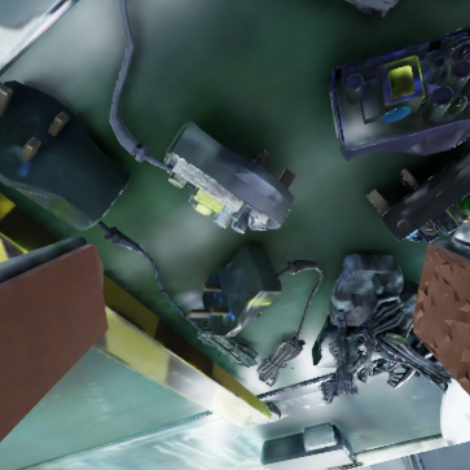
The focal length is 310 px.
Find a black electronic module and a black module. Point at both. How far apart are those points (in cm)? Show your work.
Black electronic module: at (56, 179), depth ≈ 16.6 cm
Black module: at (439, 99), depth ≈ 13.7 cm
Gap in the image plane ≈ 19.0 cm
Depth gap = 16.6 - 13.7 = 2.9 cm
Straight-line distance = √(gap in the image plane² + depth gap²) = √(19.0² + 2.9²) = 19.2 cm
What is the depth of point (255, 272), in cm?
22.7
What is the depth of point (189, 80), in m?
0.175
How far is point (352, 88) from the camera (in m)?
0.149
